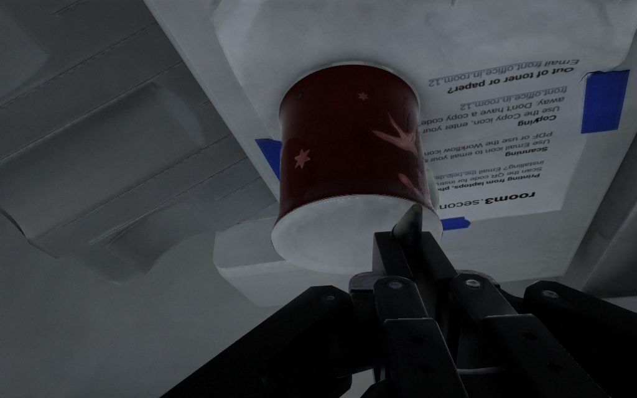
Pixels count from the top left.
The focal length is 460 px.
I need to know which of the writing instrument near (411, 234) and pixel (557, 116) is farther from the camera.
Pixel (557, 116).
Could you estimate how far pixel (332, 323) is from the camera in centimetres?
11.1 cm.
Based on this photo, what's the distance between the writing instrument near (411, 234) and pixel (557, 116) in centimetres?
21.1 cm.
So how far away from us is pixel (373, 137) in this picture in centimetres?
23.3 cm.
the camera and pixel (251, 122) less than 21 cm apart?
No.
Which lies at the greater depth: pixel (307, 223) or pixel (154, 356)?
Pixel (154, 356).
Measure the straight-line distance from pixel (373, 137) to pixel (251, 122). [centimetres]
10.4 cm.
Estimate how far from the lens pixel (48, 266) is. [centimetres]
103.3 cm.
